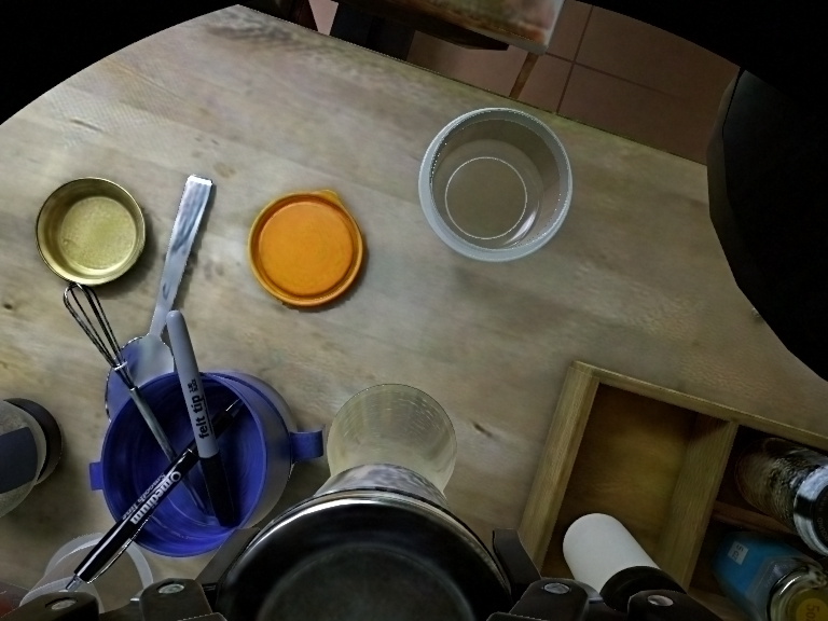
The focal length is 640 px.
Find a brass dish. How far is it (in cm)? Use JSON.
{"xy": [101, 234], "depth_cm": 44.8}
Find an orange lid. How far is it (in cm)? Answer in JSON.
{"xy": [314, 257], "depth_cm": 44.9}
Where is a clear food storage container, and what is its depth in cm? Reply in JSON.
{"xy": [478, 216], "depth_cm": 45.1}
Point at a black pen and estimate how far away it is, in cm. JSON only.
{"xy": [191, 455], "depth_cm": 39.0}
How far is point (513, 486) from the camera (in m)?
0.457
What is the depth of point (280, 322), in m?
0.454
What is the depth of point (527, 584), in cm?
13.4
